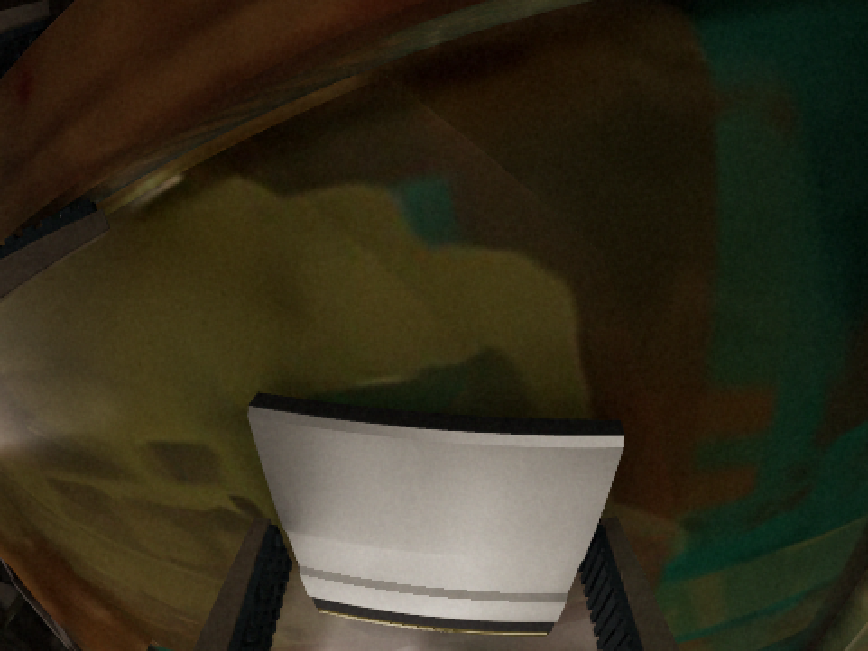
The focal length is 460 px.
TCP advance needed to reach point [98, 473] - 1.2 cm.
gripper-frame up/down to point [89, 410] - 1.8 cm up.
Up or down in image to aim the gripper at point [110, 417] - Up.
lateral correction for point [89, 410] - 11.5 cm left.
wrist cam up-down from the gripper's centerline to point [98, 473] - 1.7 cm down.
